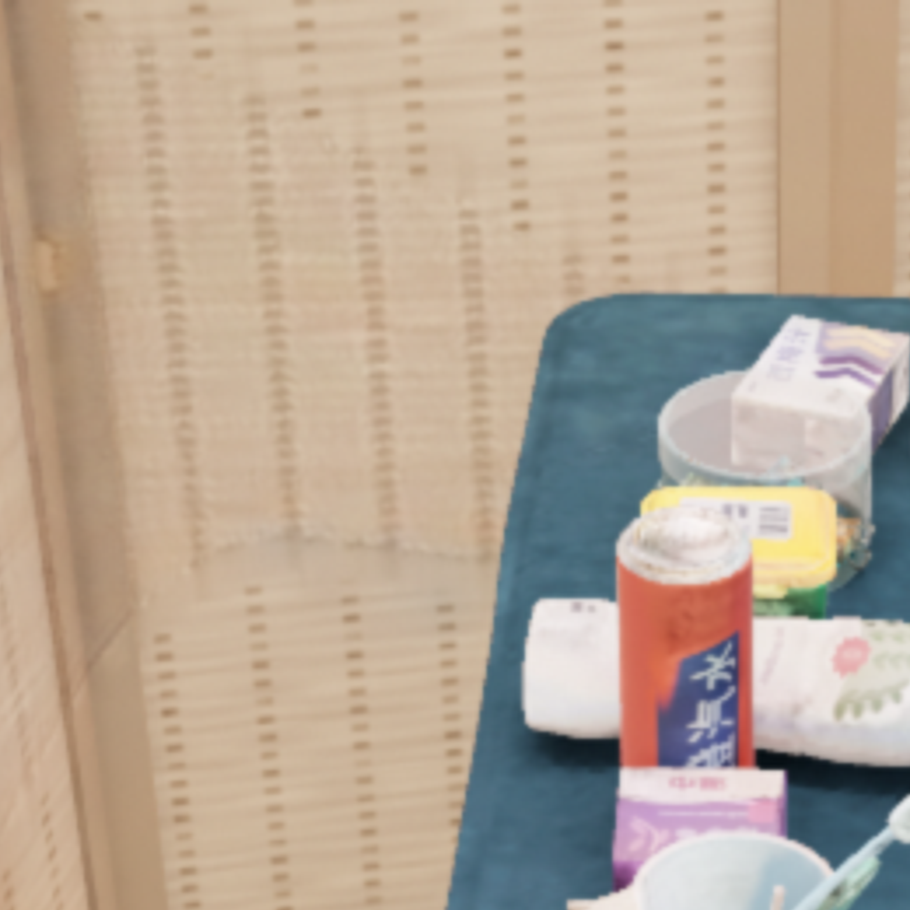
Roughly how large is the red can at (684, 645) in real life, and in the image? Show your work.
Physical span ≈ 11.1 cm
Endpoints: (684, 504), (684, 769)
Span in pixels = 769 - 504 = 265 px
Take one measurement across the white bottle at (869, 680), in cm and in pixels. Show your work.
Physical span ≈ 6.2 cm
Endpoints: (869, 620), (869, 762)
Span in pixels = 762 - 620 = 142 px
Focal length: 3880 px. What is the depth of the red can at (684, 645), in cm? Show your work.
Depth = focal length · physical span / span in pixels = 3880 · 11.1 / 265 = 162.5 cm
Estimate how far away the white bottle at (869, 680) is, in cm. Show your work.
Depth = focal length · physical span / span in pixels = 3880 · 6.2 / 142 = 169.4 cm
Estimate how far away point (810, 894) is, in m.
1.497
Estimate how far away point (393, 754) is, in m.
2.608
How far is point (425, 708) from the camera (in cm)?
259.2
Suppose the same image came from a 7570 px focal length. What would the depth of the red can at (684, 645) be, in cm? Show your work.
Depth = focal length · physical span / span in pixels = 7570 · 11.1 / 265 = 317.1 cm
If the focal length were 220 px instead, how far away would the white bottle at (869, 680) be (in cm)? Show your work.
Depth = focal length · physical span / span in pixels = 220 · 6.2 / 142 = 9.6 cm
